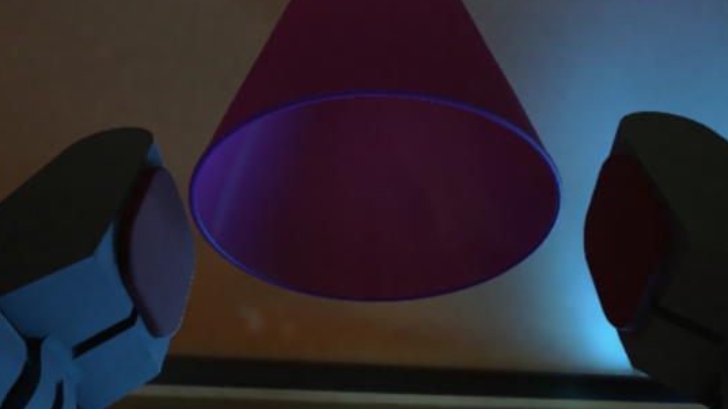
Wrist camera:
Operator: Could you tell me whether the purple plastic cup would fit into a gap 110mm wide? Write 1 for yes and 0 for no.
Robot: 1
